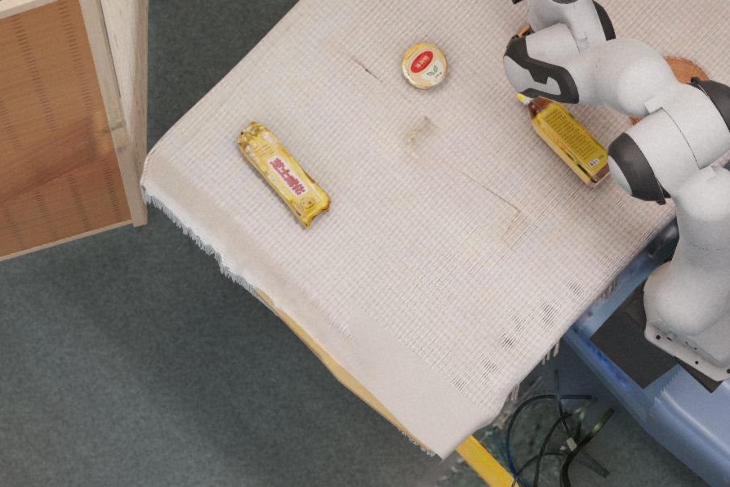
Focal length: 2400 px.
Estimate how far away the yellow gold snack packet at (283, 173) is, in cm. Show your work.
True size ≈ 19.8 cm
Endpoints: (243, 129), (319, 213)
Apparent size = √((319 − 243)² + (213 − 129)²) = 113 px
Distance from the camera = focal length × true size ÷ apparent size = 2400 × 19.8 ÷ 113 = 420.5 cm
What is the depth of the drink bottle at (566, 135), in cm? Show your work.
True size ≈ 6.7 cm
Endpoints: (553, 149), (580, 123)
Apparent size = √((580 − 553)² + (149 − 123)²) = 37 px
Distance from the camera = focal length × true size ÷ apparent size = 2400 × 6.7 ÷ 37 = 434.6 cm
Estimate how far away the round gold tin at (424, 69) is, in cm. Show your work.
True size ≈ 8.2 cm
Endpoints: (424, 43), (424, 89)
Apparent size = 89 − 43 = 46 px
Distance from the camera = focal length × true size ÷ apparent size = 2400 × 8.2 ÷ 46 = 427.8 cm
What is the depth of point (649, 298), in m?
4.096
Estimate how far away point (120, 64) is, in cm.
386.4
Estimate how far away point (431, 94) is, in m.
4.194
